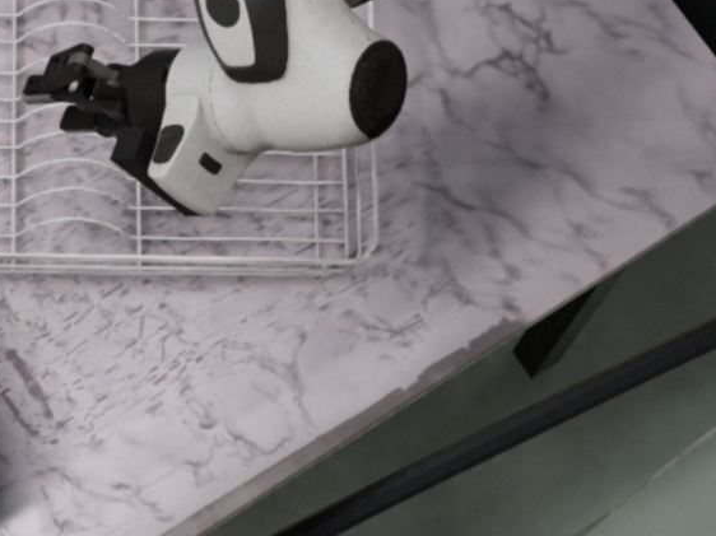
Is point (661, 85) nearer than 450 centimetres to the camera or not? Yep
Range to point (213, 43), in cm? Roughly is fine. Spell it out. Two hundred fifteen centimetres
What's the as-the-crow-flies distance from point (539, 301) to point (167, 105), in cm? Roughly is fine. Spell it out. Sixty-three centimetres
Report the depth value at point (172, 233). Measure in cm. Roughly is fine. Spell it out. Two hundred seventy-one centimetres
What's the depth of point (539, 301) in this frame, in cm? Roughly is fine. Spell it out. Two hundred seventy-four centimetres
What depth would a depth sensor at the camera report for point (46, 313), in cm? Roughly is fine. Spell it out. Two hundred sixty-seven centimetres
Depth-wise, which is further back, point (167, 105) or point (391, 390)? Point (391, 390)
